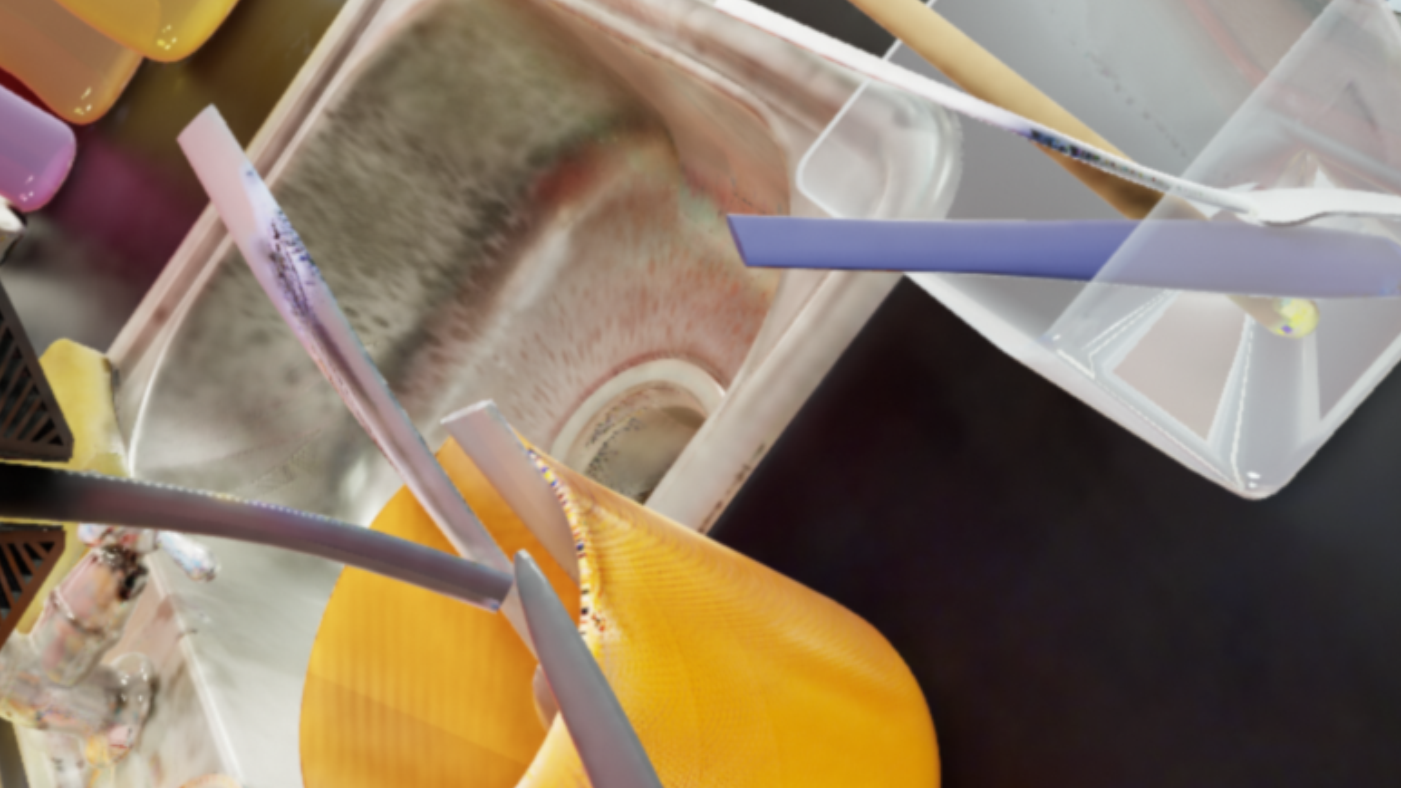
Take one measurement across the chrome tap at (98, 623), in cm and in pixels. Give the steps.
Actual size ≈ 7.0 cm
Endpoints: (46, 731), (134, 552)
Apparent size = sqrt((134 - 46)^2 + (731 - 552)^2) = 199 px
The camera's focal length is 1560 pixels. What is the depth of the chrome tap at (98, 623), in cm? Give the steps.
Distance from the camera = focal length * actual size / apparent size = 1560 * 7.0 / 199 = 54.9 cm
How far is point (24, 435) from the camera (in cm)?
18.5
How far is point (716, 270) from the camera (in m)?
0.628
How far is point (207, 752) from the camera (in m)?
0.515
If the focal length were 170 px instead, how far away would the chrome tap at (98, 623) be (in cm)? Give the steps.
Distance from the camera = focal length * actual size / apparent size = 170 * 7.0 / 199 = 6.0 cm
